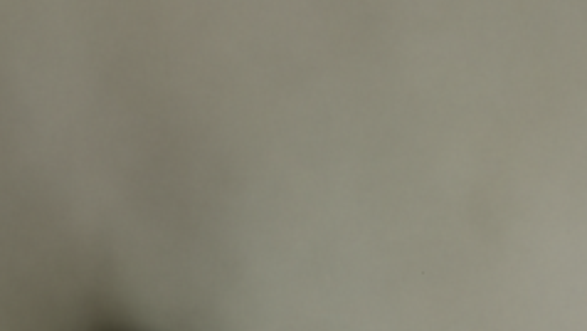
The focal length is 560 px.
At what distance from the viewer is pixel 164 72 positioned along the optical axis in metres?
0.23

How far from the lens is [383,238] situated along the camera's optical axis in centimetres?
23.5

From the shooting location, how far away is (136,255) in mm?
221

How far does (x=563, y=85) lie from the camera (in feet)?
0.82

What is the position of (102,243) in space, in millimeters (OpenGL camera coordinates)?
(-79, -32, -220)

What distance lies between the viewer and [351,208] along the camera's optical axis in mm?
234

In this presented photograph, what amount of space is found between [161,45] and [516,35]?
0.14m

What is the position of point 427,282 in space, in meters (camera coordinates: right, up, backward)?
(0.054, -0.049, -0.237)

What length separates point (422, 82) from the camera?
0.24m

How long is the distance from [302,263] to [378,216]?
0.120ft

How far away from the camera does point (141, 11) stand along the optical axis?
228 mm

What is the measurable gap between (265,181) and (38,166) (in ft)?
0.31

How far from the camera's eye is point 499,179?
24.3 centimetres

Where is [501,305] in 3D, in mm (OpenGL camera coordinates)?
(83, -58, -240)

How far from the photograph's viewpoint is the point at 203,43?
0.755ft
